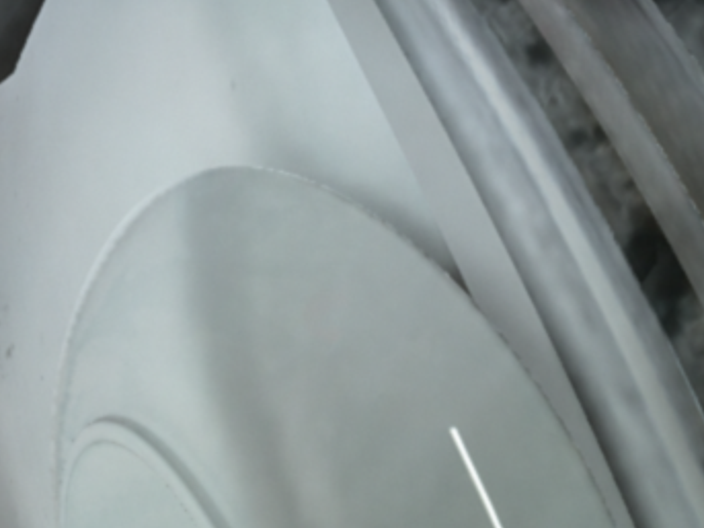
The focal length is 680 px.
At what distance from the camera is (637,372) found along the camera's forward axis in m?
0.101

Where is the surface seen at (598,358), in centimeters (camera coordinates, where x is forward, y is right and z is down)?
(10.7, 4.1, 1.5)

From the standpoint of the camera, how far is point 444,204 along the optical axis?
0.369ft

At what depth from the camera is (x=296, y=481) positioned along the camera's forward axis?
3.07 inches

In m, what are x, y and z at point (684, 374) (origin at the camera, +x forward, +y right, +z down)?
(0.097, 0.052, 0.017)

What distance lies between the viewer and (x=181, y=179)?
120mm

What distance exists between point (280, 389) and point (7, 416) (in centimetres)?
29.9

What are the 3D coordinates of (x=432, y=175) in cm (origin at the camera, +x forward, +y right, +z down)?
(11.5, 1.4, -1.5)

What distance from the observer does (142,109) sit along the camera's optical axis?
0.185 meters

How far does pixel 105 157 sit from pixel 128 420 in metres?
0.121

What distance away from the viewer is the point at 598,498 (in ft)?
0.207

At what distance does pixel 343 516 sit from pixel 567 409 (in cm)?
4.7

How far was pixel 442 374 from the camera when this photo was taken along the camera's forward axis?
73 mm

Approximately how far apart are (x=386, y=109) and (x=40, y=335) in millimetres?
206

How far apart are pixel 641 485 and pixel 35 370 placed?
0.252 m

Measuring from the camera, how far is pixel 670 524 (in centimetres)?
9.6

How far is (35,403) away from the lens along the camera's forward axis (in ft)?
0.900

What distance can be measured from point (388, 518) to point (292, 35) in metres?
0.100
